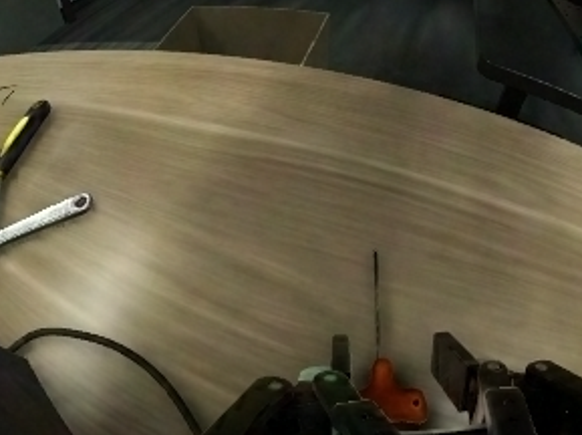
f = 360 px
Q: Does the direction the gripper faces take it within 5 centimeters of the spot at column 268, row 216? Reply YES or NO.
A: NO.
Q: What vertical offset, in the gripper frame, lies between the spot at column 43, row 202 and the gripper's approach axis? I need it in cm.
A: Up 7.2 centimeters.
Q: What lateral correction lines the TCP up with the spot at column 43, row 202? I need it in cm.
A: Left 25.7 centimeters.
